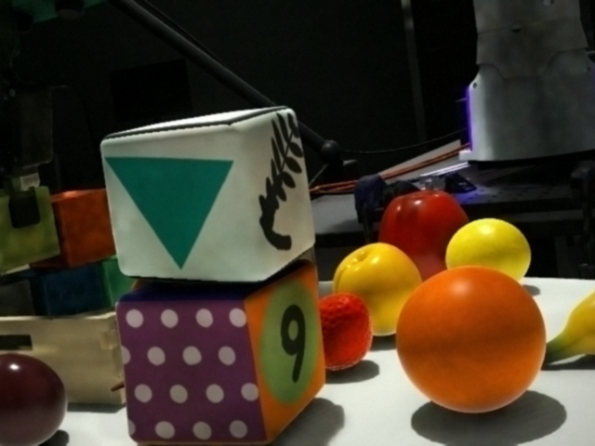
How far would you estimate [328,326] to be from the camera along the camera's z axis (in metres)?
0.513

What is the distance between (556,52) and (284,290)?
61.0 cm

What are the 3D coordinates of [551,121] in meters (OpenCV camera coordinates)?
(0.268, -0.107, 0.952)

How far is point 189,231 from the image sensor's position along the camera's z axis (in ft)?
1.387

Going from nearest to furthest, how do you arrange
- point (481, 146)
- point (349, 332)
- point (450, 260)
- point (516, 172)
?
point (349, 332) < point (450, 260) < point (481, 146) < point (516, 172)

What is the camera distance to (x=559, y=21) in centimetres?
94.6

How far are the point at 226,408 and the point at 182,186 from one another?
0.108 meters

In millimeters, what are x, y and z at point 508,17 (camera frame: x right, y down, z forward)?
(222, -217, 950)

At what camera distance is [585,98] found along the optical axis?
95.8 centimetres

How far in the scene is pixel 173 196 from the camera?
42.1 centimetres

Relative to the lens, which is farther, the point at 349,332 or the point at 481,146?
the point at 481,146

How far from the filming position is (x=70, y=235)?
0.692 metres

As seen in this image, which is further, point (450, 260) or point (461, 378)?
point (450, 260)

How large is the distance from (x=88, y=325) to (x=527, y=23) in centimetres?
61.7

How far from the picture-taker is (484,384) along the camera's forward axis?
40.7 centimetres

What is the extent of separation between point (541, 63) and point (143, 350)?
25.51 inches

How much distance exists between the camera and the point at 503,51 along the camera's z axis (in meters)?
0.960
